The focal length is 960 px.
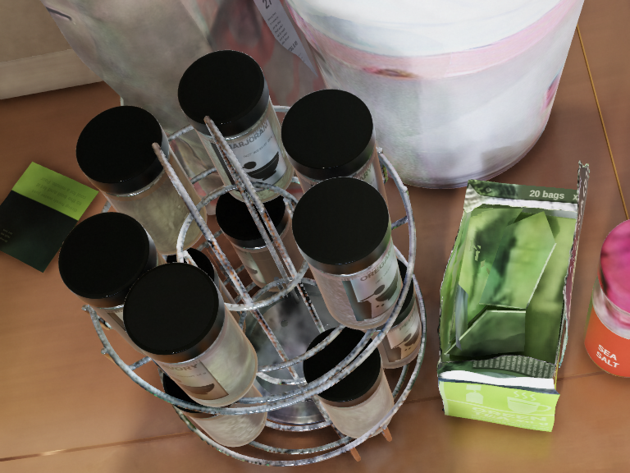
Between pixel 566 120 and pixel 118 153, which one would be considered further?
pixel 566 120

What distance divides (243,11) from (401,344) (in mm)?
229

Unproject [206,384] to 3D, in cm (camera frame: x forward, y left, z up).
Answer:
(46.8, 5.3, -7.2)

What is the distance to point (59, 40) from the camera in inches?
29.39

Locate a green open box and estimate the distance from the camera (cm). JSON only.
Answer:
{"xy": [504, 345], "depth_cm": 57.6}

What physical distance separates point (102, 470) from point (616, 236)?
0.37 meters

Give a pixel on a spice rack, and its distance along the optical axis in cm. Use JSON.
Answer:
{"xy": [280, 360], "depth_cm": 65.4}

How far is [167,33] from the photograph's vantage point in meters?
0.54

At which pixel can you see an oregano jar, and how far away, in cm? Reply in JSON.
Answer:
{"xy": [353, 273], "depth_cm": 43.8}

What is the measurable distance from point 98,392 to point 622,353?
35.4cm

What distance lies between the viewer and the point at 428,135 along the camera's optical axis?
616 millimetres

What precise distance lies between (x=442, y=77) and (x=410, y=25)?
6.3 centimetres

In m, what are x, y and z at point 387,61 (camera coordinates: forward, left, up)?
(0.537, -0.041, 0.098)

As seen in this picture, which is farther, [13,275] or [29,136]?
[29,136]

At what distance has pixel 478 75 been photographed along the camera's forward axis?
0.55 metres

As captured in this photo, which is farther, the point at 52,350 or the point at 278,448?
the point at 52,350

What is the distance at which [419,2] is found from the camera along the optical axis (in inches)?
18.02

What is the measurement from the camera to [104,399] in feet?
2.21

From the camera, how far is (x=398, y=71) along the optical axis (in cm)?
54.5

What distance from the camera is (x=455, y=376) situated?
550 mm
